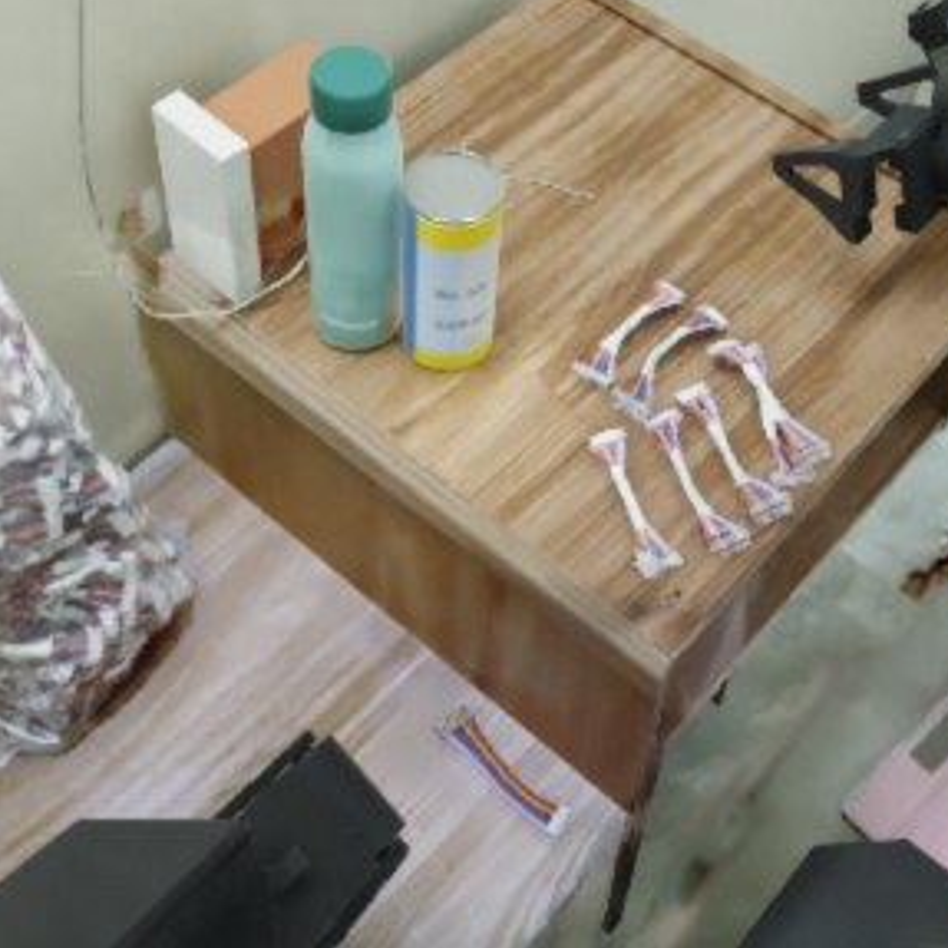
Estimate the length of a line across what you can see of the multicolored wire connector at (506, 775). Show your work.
Real span ≈ 10.7 cm
Opposite edges: (448, 717), (561, 830)
Span in the image = √((561 - 448)² + (830 - 717)²) = 160 px
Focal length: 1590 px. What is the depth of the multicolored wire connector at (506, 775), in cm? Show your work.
Distance = focal length · real span / span in the image = 1590 · 10.7 / 160 = 106.3 cm
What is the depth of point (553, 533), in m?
0.931
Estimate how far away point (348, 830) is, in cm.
72.5
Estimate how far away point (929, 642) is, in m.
1.862
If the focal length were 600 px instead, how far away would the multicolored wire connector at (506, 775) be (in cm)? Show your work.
Distance = focal length · real span / span in the image = 600 · 10.7 / 160 = 40.1 cm
